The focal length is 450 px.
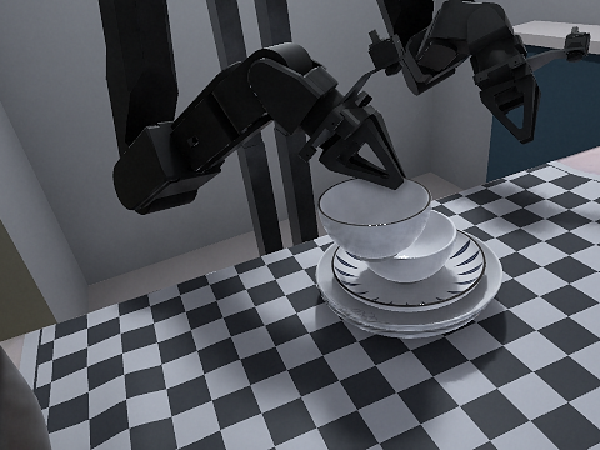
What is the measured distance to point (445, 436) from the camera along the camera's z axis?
42.1 centimetres

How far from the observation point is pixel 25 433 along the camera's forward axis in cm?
30.2

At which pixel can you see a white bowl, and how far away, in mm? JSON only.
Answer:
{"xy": [401, 215], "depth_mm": 495}

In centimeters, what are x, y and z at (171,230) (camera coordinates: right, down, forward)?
(-65.5, 2.9, 224.4)

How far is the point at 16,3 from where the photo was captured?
5.188 feet

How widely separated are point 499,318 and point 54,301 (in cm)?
152.1

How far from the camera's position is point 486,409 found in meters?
0.440

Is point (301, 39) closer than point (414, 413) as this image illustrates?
No

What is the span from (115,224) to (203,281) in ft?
5.369

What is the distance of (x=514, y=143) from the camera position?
1888mm

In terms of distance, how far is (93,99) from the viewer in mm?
1828

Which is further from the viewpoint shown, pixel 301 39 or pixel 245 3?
pixel 301 39

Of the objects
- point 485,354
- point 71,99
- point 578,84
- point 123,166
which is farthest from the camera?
point 71,99

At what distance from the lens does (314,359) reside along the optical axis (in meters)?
0.512

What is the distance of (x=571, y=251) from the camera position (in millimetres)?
621

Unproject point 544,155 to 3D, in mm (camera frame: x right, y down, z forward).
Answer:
(918, -262, 1775)

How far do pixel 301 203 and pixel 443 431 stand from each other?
0.675 m

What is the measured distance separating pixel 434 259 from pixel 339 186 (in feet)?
0.422
